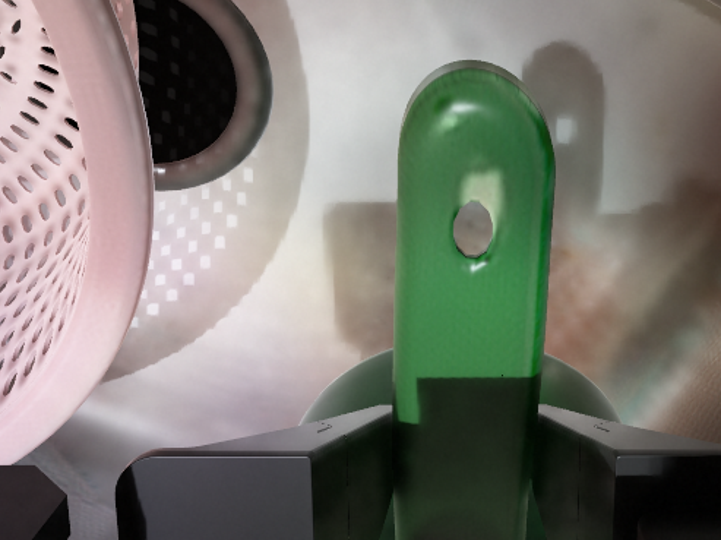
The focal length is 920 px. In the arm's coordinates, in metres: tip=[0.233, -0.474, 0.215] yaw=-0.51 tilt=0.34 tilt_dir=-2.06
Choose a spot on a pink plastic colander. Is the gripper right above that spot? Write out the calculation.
Pink plastic colander: pixel (92, 289)
Going straight down, the gripper lands at: (466, 117)
Gap right in the picture ≈ -0.096 m
Gap up in the picture ≈ 0.009 m, ignoring height (the point only appears below the landing spot because of the viewpoint)
Picture right, in the arm's axes = (cos(yaw), sin(yaw)) = (cos(-0.51), sin(-0.51)) = (0.873, -0.488)
Picture up, in the arm's axes = (-sin(yaw), cos(yaw)) = (0.488, 0.873)
Move = gap right × picture right + gap up × picture up = -0.096 × (0.873, -0.488) + 0.009 × (0.488, 0.873) = (-0.079, 0.055) m
Goal = tip + move = (0.233, -0.474) + (-0.079, 0.055) = (0.154, -0.419) m
Distance to move = √((-0.079)² + 0.055²) = 0.096 m
Lined up (within 0.02 m)? 0.096 ≥ 0.02, so no
